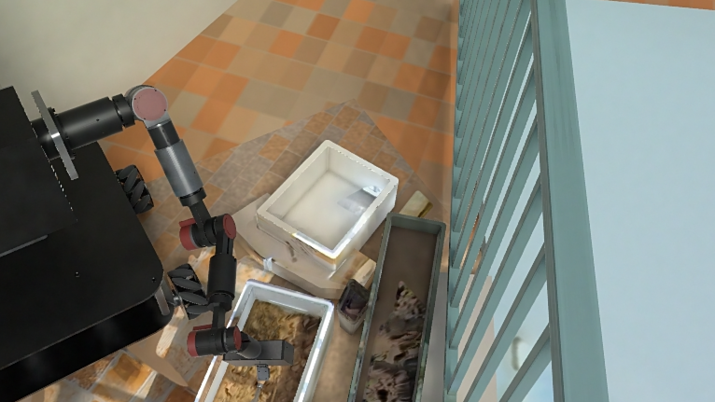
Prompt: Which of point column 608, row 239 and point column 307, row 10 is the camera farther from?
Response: Point column 307, row 10

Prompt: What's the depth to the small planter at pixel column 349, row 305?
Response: 6 feet

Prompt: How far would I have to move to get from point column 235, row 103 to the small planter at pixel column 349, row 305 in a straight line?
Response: 3 feet

